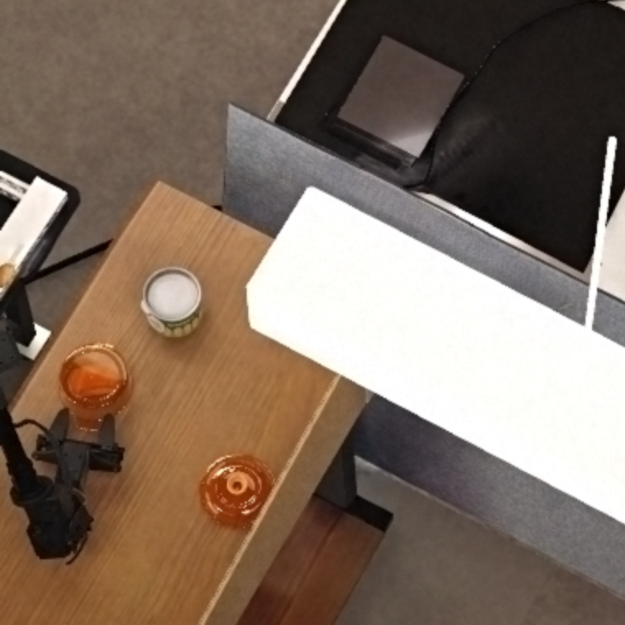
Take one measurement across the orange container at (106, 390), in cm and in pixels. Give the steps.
Actual size ≈ 8.6 cm
Edge pixels: (62, 402), (128, 365)
Size in pixels = √((128 − 62)² + (402 − 365)²) = 76 px
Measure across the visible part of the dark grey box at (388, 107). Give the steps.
Actual size ≈ 14.3 cm
Edge pixels: (360, 152), (423, 54)
Size in pixels = √((423 − 360)² + (152 − 54)²) = 117 px
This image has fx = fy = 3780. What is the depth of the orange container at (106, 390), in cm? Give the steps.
Depth = focal length × actual size / size in pixels = 3780 × 8.6 / 76 = 427.7 cm
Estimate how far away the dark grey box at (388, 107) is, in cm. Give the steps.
Depth = focal length × actual size / size in pixels = 3780 × 14.3 / 117 = 462.0 cm
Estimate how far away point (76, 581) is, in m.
4.25
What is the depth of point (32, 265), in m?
4.45
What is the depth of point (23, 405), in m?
4.33
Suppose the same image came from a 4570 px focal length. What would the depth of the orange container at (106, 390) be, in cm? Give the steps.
Depth = focal length × actual size / size in pixels = 4570 × 8.6 / 76 = 517.1 cm
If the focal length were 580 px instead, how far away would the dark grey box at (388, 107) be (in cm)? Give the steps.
Depth = focal length × actual size / size in pixels = 580 × 14.3 / 117 = 70.9 cm
